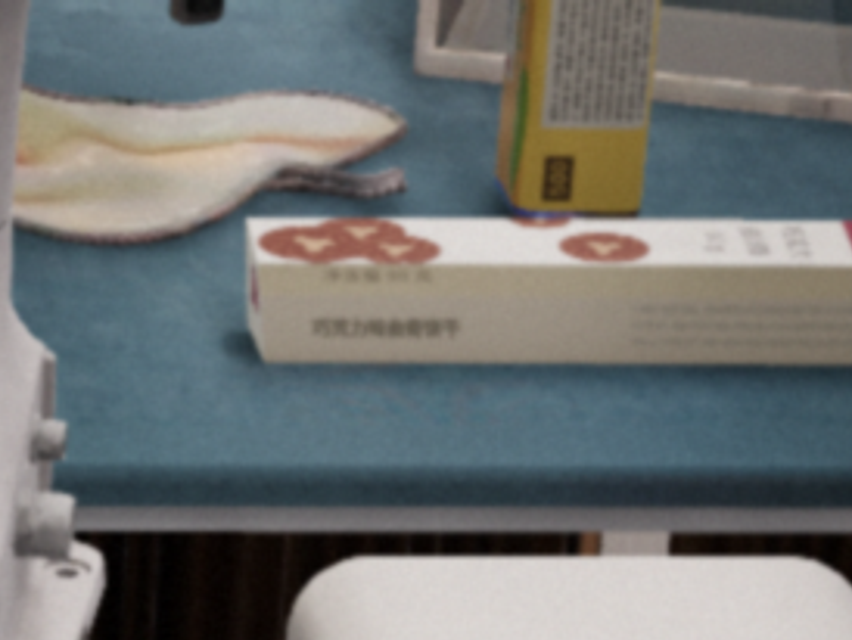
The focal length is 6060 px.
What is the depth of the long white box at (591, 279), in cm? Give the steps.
True size ≈ 5.8 cm
Opposite edges: (591, 362), (592, 220)
Size in the image = √((592 - 591)² + (362 - 220)²) = 142 px
Distance = focal length · true size / size in the image = 6060 · 5.8 / 142 = 247.5 cm
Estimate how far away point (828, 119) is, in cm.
268.1
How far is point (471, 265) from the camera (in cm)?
236.8
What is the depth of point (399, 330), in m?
2.376
